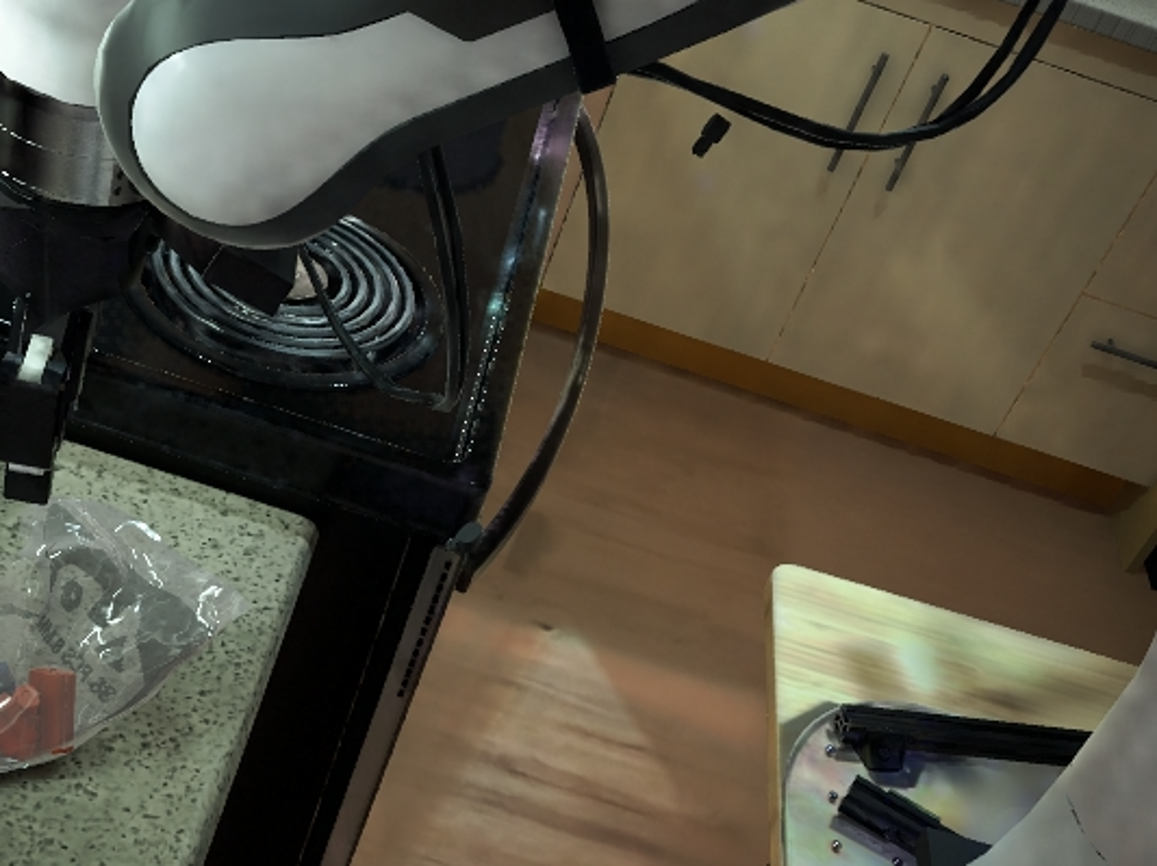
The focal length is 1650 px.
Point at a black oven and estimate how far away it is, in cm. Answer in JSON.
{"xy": [407, 623], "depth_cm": 111.6}
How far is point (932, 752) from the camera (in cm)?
111.6
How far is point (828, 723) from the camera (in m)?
1.114
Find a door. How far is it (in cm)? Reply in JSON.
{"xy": [886, 179], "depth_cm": 257.2}
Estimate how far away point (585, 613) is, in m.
2.375
